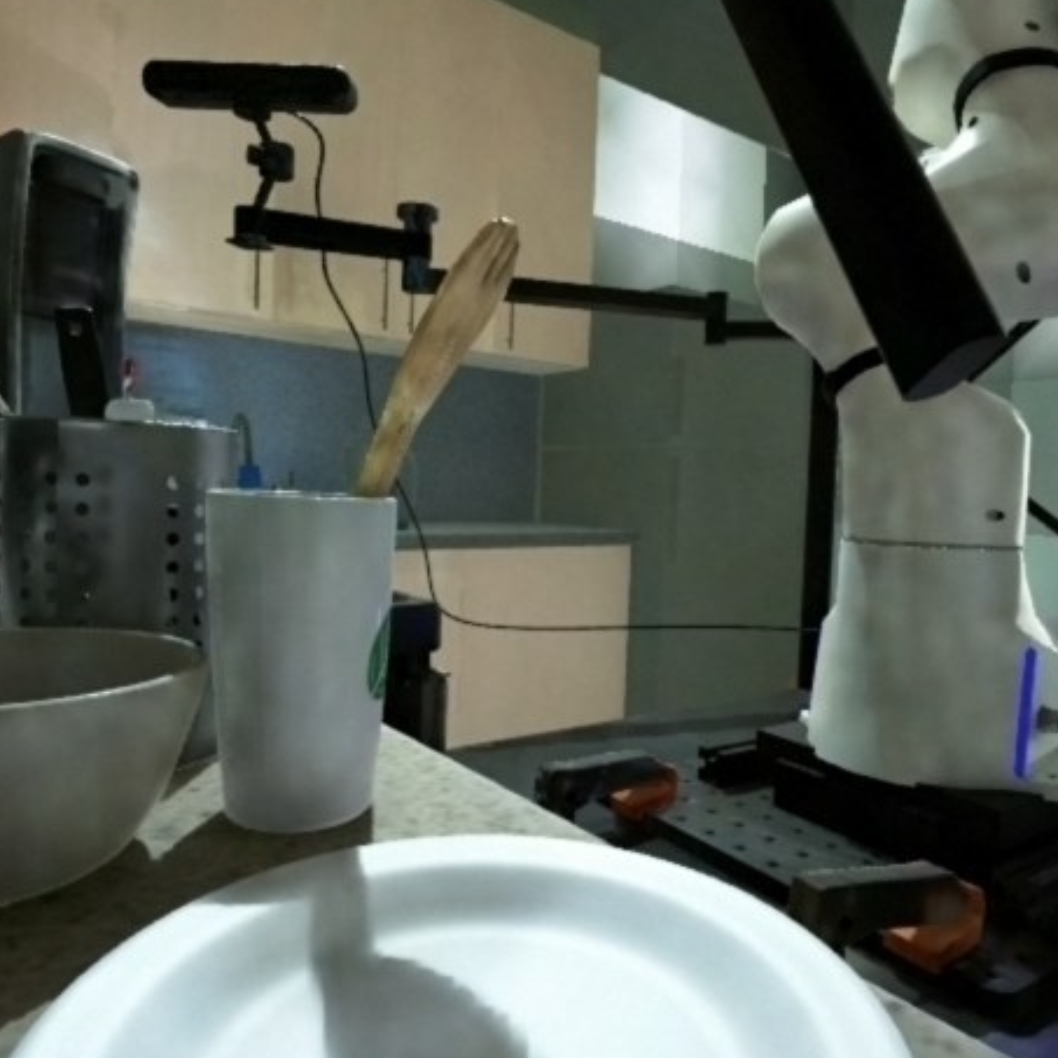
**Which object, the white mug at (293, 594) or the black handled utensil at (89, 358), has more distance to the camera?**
The black handled utensil

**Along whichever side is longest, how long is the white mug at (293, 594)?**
Roughly 14.9 cm

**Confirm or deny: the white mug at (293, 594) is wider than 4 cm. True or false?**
True

